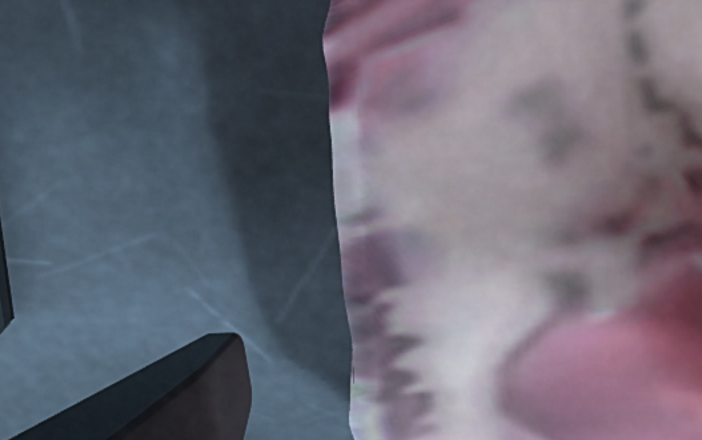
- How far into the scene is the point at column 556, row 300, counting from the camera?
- 5.2in
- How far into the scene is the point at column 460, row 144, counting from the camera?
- 5.7in
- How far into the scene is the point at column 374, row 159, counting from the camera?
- 6.3in
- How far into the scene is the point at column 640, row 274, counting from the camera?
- 4.7in
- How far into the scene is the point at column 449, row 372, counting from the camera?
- 6.6in
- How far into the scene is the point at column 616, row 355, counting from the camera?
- 5.2in
